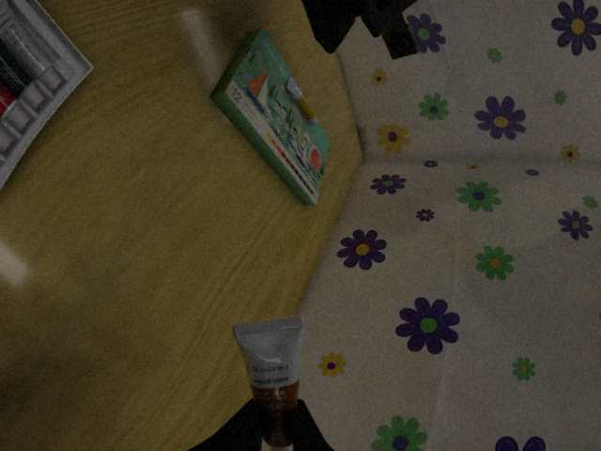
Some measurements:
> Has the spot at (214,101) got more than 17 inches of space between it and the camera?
No.
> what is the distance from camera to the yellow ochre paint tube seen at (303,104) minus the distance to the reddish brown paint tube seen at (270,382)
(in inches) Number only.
8.9
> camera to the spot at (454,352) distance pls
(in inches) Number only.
10.3
